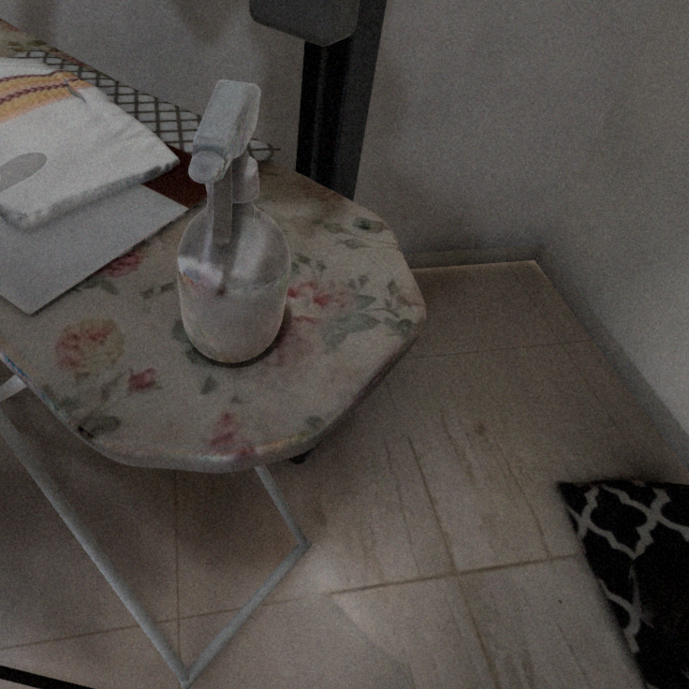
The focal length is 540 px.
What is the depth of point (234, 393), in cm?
40.5
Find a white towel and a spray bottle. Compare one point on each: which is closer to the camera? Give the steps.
White towel: at (67, 117), depth ≈ 65.4 cm
Spray bottle: at (221, 313), depth ≈ 35.3 cm
Comparison: 35.3 < 65.4
Answer: spray bottle
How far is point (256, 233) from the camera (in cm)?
34.8
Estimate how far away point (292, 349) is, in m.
0.437
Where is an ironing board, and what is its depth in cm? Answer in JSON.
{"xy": [270, 401], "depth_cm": 40.2}
